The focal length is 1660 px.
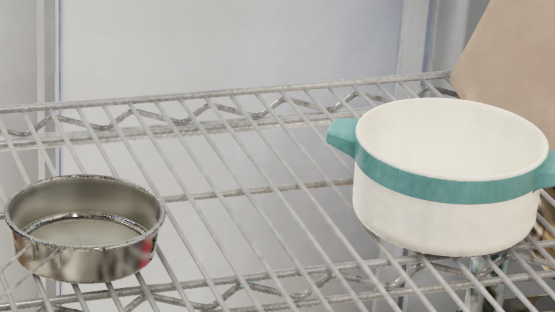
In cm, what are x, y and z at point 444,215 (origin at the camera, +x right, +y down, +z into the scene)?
(10.4, 3.7, 102.8)

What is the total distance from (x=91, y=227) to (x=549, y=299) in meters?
1.109

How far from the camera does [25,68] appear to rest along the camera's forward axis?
189.3 cm

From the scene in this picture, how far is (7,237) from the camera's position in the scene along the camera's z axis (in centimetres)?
197.8

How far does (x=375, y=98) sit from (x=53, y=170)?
0.297 metres

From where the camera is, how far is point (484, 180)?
101.8 cm

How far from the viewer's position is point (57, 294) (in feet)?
6.656

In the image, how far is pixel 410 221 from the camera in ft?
3.402

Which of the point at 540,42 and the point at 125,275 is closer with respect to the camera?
the point at 125,275

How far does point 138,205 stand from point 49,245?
93 mm

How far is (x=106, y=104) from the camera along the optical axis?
123.6cm

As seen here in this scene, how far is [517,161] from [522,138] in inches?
0.69

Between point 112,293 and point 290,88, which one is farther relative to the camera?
point 290,88

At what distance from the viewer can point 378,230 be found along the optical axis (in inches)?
41.57

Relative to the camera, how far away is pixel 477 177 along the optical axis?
1017 millimetres

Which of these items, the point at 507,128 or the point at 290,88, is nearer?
the point at 507,128

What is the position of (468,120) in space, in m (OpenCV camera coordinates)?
(0.129, -0.024, 1.128)
